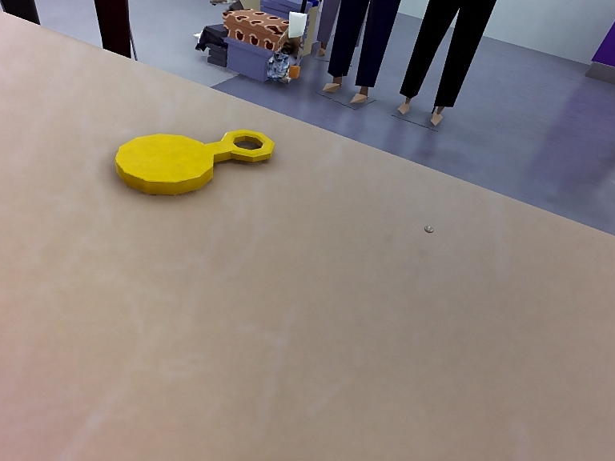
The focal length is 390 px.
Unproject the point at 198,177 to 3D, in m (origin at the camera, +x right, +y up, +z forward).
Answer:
(-0.041, 0.020, 0.147)

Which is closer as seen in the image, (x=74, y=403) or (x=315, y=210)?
(x=74, y=403)

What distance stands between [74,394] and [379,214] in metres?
0.118

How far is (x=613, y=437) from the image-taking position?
0.102 metres

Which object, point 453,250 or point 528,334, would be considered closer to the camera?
point 528,334

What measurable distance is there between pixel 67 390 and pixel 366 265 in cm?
9.1

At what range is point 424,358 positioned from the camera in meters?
0.110

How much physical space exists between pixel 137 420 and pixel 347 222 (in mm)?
96

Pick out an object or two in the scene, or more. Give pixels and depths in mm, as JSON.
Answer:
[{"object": "round tag", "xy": [163, 158], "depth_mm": 152}]

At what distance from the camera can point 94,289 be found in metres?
0.108

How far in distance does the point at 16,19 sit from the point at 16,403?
28.6cm

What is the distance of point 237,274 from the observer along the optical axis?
12.2 cm

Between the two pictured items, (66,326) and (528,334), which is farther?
(528,334)

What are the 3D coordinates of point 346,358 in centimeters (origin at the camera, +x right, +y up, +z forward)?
(1.0, -3.4, 10.5)

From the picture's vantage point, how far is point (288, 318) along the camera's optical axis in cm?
11.2

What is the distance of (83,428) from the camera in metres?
0.081

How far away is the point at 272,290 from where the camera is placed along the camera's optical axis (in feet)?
0.392

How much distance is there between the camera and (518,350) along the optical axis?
0.118 m
